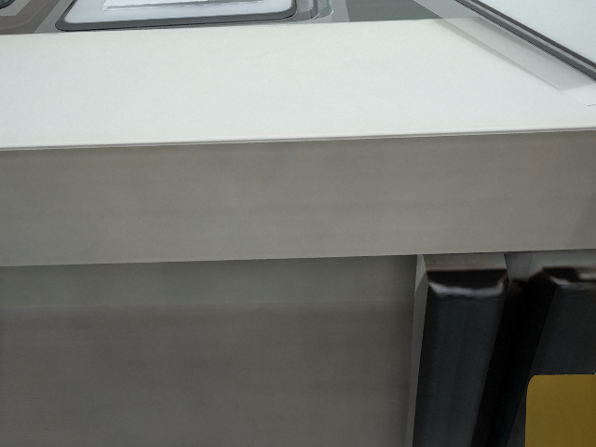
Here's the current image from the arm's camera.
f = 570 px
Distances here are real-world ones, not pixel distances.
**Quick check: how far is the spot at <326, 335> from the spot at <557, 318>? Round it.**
7 centimetres

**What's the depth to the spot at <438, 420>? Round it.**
16 centimetres

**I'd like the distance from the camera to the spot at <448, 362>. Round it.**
15 centimetres

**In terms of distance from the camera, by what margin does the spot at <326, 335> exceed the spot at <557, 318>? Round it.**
4 centimetres

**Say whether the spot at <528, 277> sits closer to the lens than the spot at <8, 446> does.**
Yes

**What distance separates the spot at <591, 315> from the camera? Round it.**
13 centimetres

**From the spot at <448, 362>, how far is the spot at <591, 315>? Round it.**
4 centimetres

